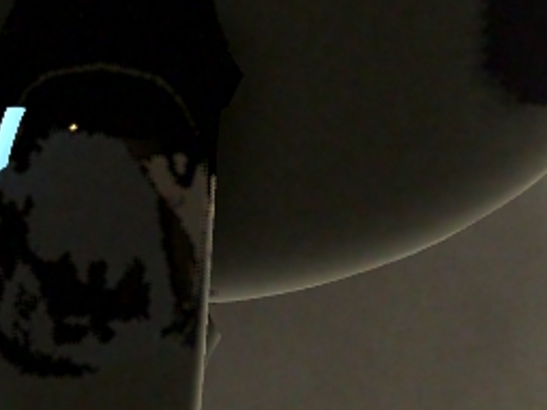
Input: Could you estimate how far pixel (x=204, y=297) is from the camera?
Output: 120 mm
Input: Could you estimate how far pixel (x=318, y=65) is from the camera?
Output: 141 mm
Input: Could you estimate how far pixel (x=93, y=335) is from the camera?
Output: 117 mm
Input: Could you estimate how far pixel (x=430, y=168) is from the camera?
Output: 153 mm
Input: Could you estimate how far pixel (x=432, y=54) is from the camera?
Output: 145 mm
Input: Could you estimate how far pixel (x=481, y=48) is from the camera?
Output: 147 mm
